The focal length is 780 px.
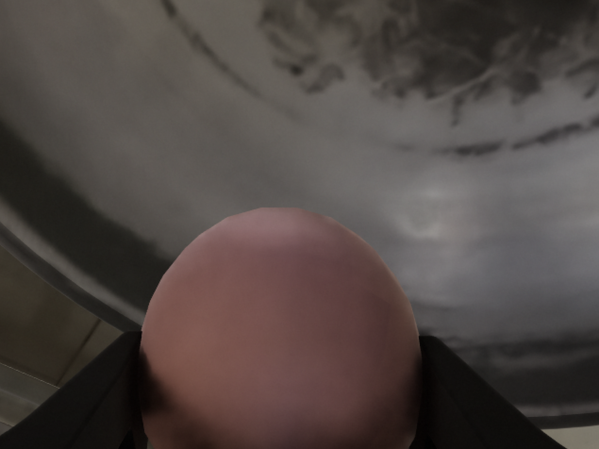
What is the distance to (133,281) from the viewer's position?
0.217 meters

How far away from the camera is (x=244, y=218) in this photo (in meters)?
0.114

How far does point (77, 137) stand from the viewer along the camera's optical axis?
0.745 feet

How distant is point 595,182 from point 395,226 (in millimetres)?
70

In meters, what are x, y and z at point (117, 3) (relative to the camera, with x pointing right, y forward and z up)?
(-0.057, 0.243, 0.069)

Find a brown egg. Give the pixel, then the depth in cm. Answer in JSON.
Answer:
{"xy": [256, 402], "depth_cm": 9.1}

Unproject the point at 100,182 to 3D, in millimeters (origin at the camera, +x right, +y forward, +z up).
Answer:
(-59, 228, 13)

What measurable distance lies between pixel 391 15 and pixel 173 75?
0.072m

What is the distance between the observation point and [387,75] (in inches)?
10.41

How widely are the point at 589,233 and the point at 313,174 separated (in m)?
0.096

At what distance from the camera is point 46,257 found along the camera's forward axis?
0.647 feet

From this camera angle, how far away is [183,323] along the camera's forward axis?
0.323 feet

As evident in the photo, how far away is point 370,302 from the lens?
0.101 m

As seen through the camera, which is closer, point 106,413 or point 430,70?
point 106,413

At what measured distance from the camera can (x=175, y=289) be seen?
0.341 feet

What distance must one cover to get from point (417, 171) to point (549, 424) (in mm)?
98

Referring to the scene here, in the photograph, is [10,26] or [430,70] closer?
[10,26]

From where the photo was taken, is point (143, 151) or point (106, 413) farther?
point (143, 151)
